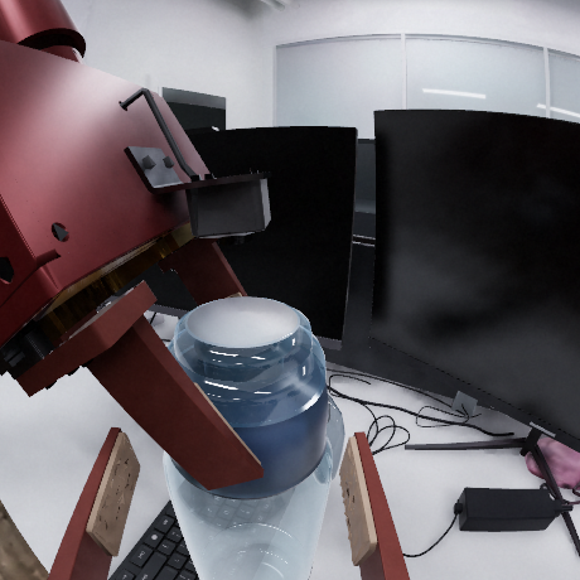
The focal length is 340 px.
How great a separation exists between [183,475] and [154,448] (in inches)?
15.42

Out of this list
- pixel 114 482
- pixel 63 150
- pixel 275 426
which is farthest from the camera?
pixel 275 426

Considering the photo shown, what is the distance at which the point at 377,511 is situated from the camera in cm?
7.9

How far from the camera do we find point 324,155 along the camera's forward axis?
43.3 centimetres

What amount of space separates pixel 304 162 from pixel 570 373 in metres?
0.434

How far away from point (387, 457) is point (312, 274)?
29.3 cm

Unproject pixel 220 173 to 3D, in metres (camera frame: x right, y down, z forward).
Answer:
(-0.103, -0.178, 0.491)

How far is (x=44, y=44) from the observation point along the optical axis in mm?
84

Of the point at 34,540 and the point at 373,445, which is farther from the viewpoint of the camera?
the point at 373,445

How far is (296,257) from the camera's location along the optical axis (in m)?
0.498

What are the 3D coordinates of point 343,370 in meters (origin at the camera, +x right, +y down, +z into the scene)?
(0.108, 0.159, 0.667)

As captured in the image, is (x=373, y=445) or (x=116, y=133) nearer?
(x=116, y=133)

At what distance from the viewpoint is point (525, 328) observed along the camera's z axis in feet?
1.130

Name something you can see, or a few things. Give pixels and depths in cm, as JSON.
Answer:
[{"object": "black monitor", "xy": [482, 247], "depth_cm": 36.6}, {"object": "black power adapter", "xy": [513, 511], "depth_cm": 29.9}]

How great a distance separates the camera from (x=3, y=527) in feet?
2.474

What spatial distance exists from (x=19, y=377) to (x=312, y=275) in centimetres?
44.8

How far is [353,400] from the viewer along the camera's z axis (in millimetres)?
566

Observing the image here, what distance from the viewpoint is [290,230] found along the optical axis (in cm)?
48.7
